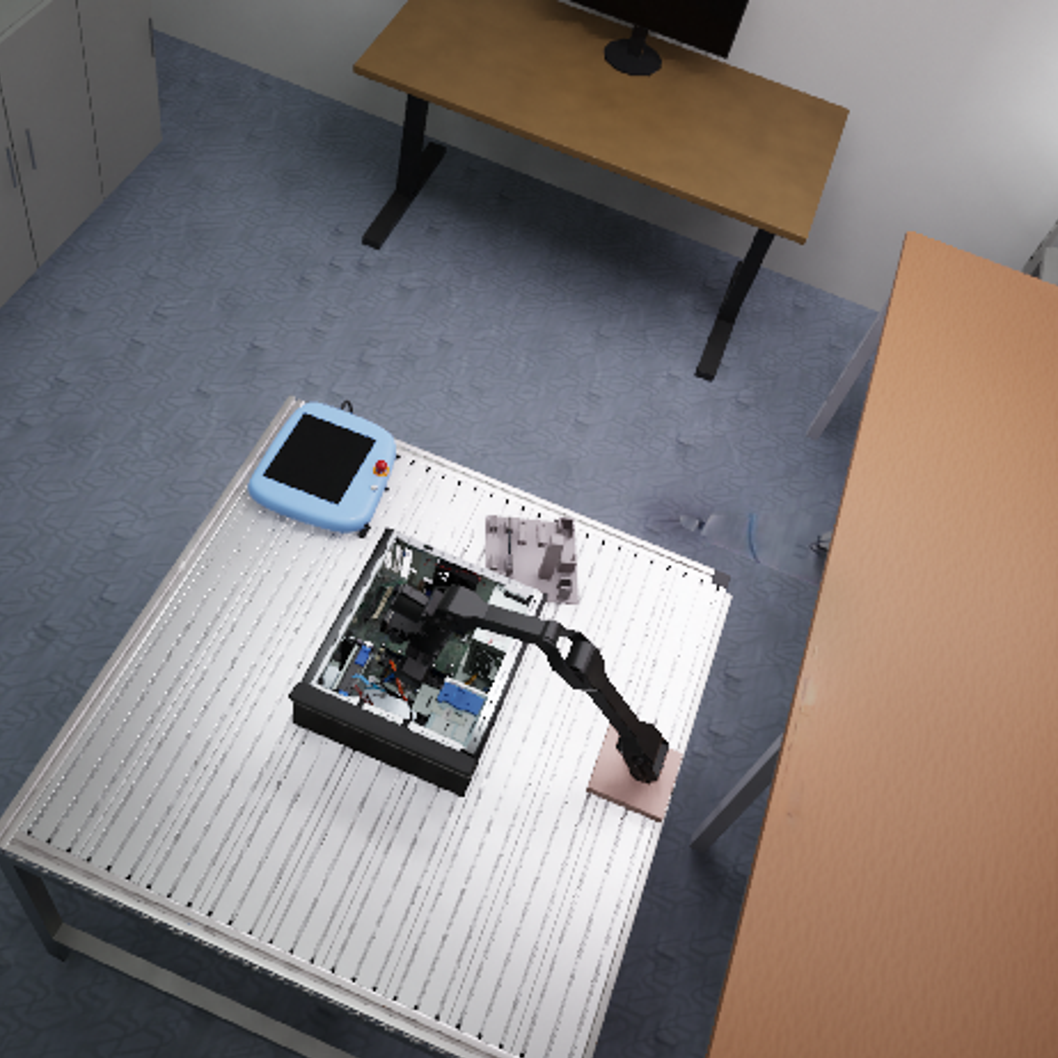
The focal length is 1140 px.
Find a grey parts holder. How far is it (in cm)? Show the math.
Position in the image: (546, 562)
Edge pixels: (486, 559), (577, 559)
Size in the image = 577 - 486 = 91 px
True size: about 21.1 cm
Depth = focal length * true size / size in the image = 1140 * 21.1 / 91 = 264.3 cm
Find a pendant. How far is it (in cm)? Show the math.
Position in the image: (342, 493)
Edge pixels: (275, 438), (382, 492)
Size in the image = sqrt((382 - 275)^2 + (492 - 438)^2) = 120 px
True size: about 27.9 cm
Depth = focal length * true size / size in the image = 1140 * 27.9 / 120 = 265.1 cm
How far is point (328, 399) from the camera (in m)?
3.734
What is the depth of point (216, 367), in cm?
373.4
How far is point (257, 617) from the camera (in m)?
2.368
